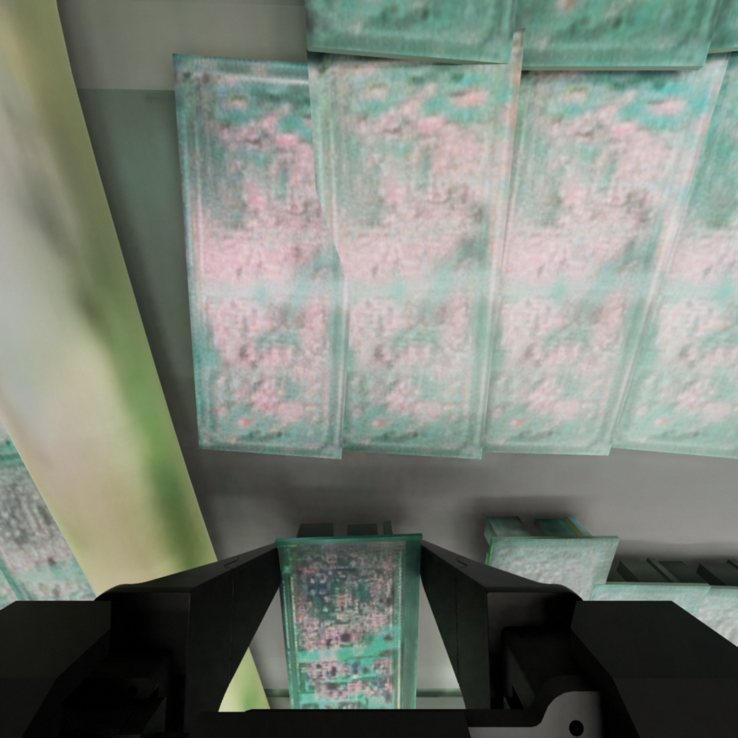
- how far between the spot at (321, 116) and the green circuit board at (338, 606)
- 8.3 in
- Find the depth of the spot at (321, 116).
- 3.4 in
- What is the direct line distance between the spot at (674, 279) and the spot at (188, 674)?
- 8.4 in
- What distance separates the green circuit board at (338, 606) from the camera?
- 5.1 in
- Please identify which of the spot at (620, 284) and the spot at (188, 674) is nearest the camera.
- the spot at (188, 674)
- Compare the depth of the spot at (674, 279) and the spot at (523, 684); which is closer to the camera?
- the spot at (523, 684)
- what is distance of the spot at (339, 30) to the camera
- 3.0 in
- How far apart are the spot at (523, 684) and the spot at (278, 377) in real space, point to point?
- 4.5 in
